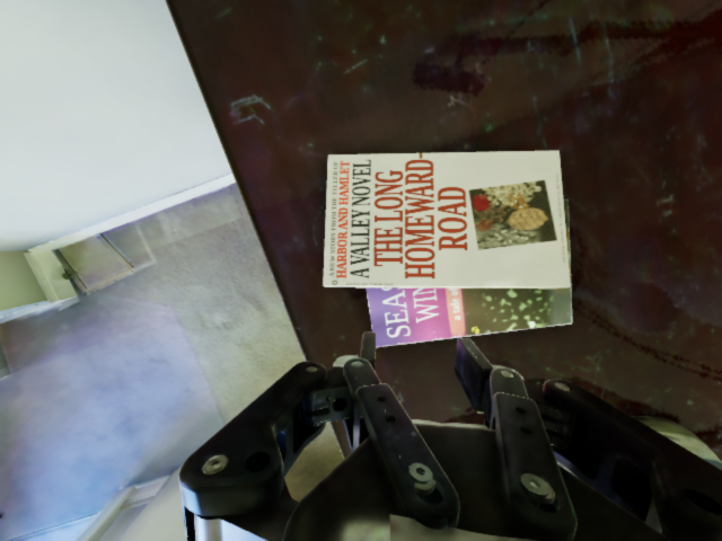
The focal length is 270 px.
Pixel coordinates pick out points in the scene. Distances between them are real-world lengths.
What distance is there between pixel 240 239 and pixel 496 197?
99.9 centimetres

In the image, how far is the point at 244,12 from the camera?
23.0cm

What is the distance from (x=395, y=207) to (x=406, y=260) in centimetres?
4.2

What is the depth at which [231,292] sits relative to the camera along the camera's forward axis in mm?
1069

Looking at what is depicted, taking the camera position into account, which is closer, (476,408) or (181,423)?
(476,408)

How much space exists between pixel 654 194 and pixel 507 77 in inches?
6.67

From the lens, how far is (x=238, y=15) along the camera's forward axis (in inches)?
9.09

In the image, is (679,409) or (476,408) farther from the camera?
(679,409)

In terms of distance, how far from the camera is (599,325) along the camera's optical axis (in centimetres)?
26.6

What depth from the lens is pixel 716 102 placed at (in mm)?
233

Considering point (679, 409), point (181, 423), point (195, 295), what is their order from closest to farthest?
point (679, 409) < point (195, 295) < point (181, 423)

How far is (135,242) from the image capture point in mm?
1048

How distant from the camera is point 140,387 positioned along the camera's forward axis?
1.145 m

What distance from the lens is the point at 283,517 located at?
0.064 metres

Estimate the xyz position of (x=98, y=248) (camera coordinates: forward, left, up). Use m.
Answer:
(1.053, 1.006, 0.084)

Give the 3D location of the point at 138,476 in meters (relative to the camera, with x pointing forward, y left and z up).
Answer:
(1.215, 0.985, -0.911)

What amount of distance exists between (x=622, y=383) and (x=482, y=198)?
247 mm
